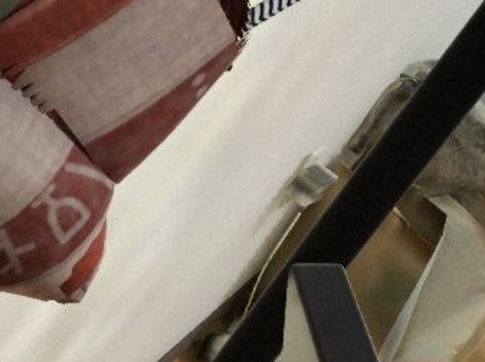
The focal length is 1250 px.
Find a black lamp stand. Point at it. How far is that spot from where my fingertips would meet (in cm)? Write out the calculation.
Where the fingertips would meet: at (70, 306), depth ~ 17.8 cm
Black lamp stand: at (256, 351), depth ~ 46.8 cm
Forward = object depth - fingertip depth = 46.8 - 17.8 = 29.0 cm
Right of the fingertips ~ 7.0 cm
Down from the fingertips ~ 5.7 cm
Total distance = sqrt(forward**2 + right**2 + down**2) = sqrt(29.0**2 + 7.0**2 + 5.7**2) = 30.4 cm
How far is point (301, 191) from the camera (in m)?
2.043
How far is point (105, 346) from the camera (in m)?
1.611
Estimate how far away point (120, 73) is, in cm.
28.4
